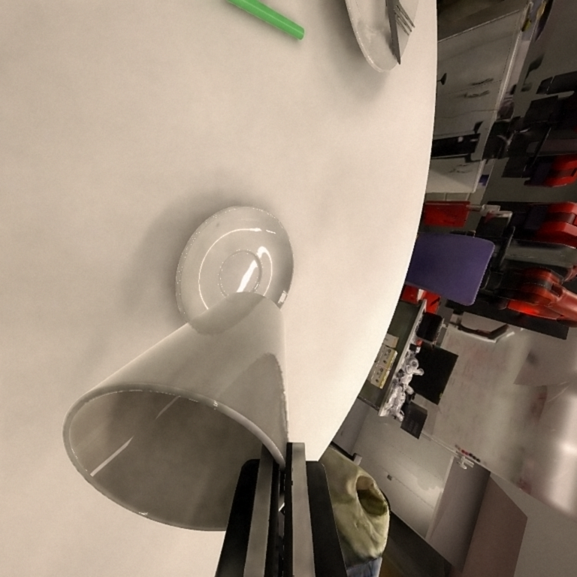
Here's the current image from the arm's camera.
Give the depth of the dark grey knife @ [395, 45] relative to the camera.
around 28.8 centimeters
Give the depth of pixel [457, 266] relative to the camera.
around 142.8 centimeters
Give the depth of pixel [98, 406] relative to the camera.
around 8.4 centimeters
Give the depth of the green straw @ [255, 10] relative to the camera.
around 16.5 centimeters
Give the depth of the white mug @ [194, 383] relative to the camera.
around 6.6 centimeters
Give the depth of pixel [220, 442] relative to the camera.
around 12.3 centimeters
